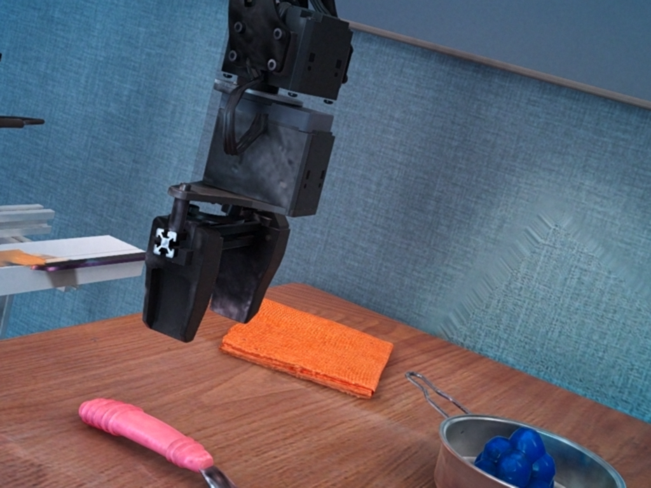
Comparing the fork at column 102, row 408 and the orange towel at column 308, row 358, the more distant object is the orange towel.
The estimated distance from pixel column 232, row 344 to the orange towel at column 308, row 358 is 5.1 cm.
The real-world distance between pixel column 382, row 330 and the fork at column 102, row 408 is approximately 34.2 cm.
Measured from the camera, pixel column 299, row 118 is 43.5 cm away.
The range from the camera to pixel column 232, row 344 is 65.6 cm.
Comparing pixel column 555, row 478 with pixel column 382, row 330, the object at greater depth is pixel column 382, row 330.
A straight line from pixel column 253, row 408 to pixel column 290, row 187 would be 18.5 cm long.
